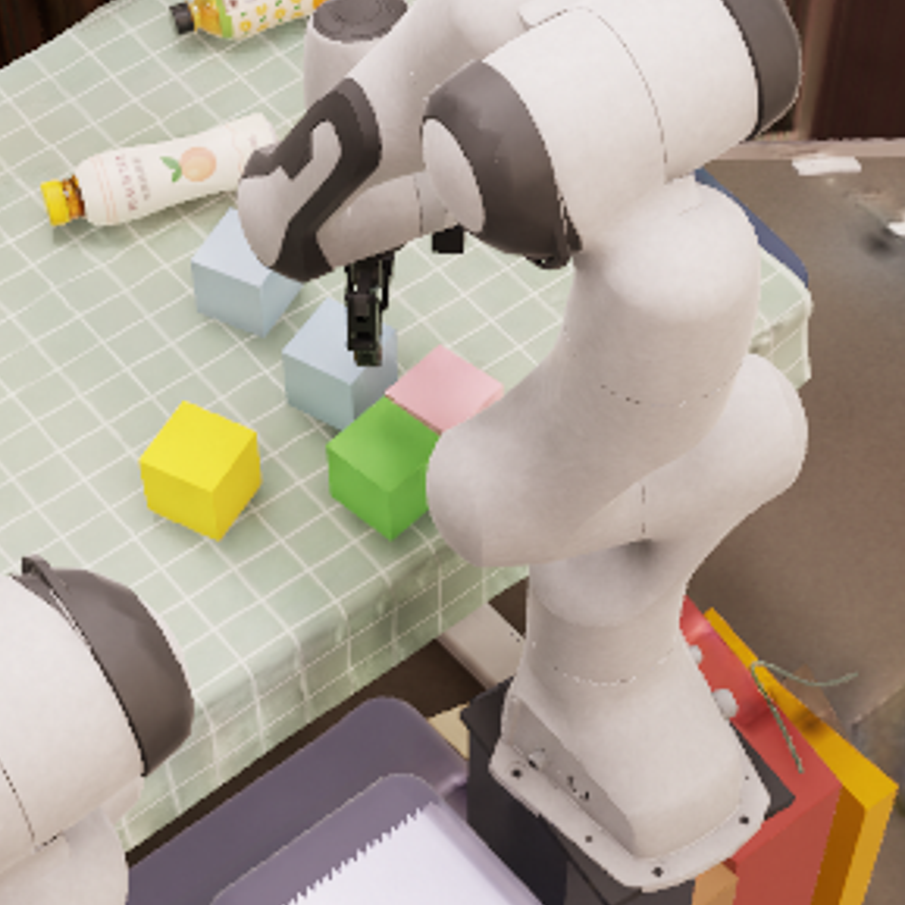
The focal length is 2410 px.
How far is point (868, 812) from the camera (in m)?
2.308
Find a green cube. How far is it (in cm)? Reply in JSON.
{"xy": [371, 468], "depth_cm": 195.1}
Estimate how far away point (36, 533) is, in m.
2.019
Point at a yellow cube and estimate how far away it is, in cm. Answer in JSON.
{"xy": [205, 493], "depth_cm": 195.3}
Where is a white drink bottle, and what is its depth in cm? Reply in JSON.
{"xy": [170, 173], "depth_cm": 217.5}
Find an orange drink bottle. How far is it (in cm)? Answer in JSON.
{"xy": [223, 7], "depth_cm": 229.0}
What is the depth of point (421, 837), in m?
1.803
